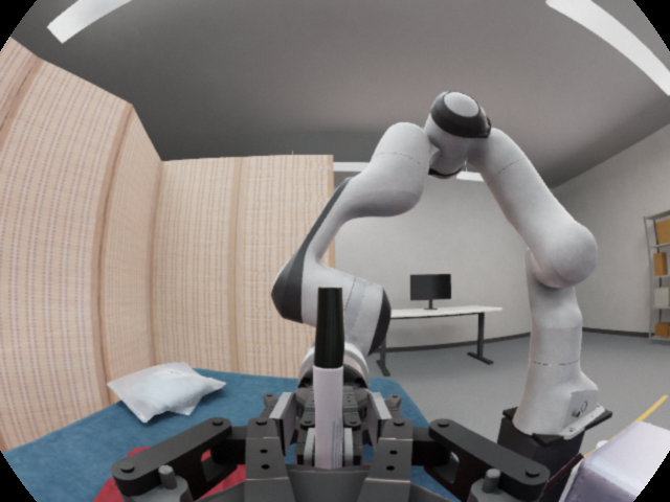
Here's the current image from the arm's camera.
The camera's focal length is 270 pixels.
how much behind the spot at pixel (280, 428) is the spot at pixel (529, 415)
(Unit: millimetres)
240 mm
If I'm looking through this camera, how far away is the spot at pixel (319, 327)? (Unit: millimetres)
143 mm
Tell me whether the white plastic bag located at (154, 388) is closer to the camera than the spot at pixel (340, 293). True or false?
False
Give the depth of the spot at pixel (338, 298) relative to the camera. (Unit: millimetres)
145 mm
Checking: how far is the spot at pixel (328, 238) from my camera right now? (Unit: millimetres)
413 mm
What depth does the camera see the spot at pixel (325, 293) at? (Unit: millimetres)
145 mm
Measure how far the white plastic bag located at (154, 388) and the spot at pixel (328, 238) are from each other. (Unit: millimetres)
516 mm
